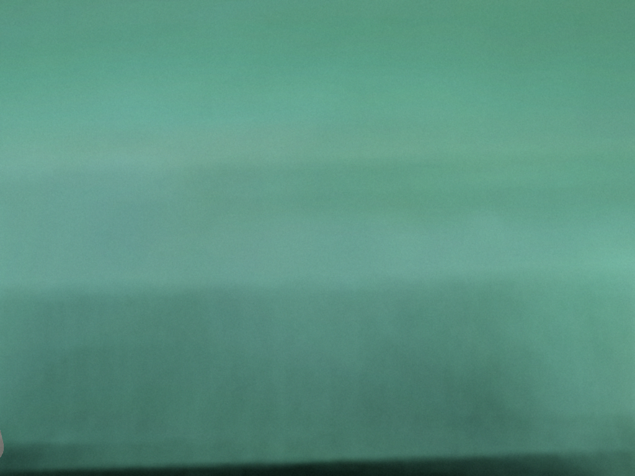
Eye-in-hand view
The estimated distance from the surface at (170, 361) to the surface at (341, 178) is 47 millimetres.
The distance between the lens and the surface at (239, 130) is 128 millimetres.
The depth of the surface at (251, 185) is 124 millimetres.
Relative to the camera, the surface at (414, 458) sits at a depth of 104 millimetres.
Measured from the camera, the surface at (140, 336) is 113 millimetres away.
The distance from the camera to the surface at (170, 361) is 111 millimetres.
